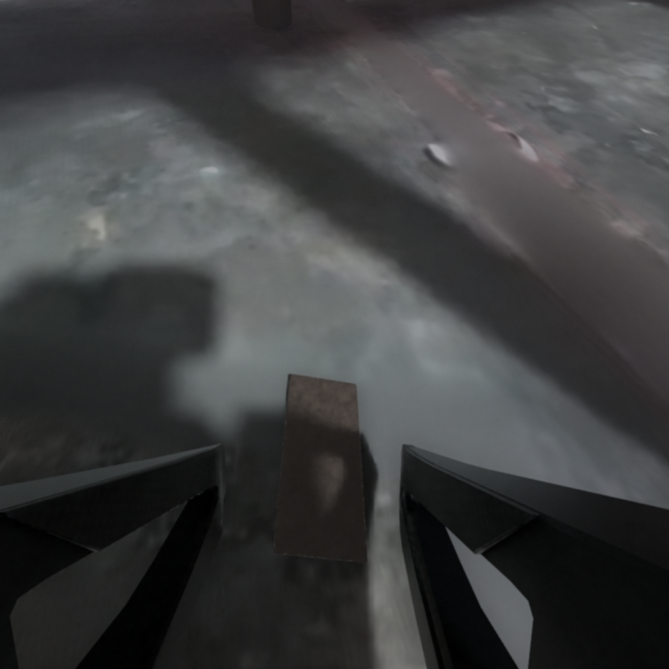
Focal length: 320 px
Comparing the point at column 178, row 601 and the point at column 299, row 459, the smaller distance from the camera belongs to the point at column 178, row 601.
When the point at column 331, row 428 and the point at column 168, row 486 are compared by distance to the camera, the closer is the point at column 168, row 486.
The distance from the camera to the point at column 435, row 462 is 6.5 cm.
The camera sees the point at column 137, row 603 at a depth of 6.2 cm.
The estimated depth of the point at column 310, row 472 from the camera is 10.6 cm.
